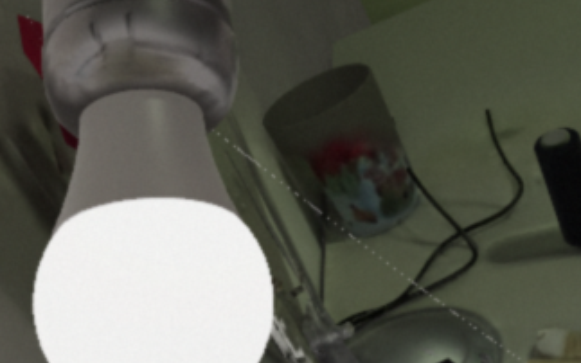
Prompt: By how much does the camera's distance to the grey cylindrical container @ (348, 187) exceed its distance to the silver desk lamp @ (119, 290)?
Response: ~108.5 centimetres.

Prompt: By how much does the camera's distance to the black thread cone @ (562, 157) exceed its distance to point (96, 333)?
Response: ~84.1 centimetres.

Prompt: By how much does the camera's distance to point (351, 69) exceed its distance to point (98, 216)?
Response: ~113.7 centimetres.

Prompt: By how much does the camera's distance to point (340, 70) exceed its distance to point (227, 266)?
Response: ~115.1 centimetres.

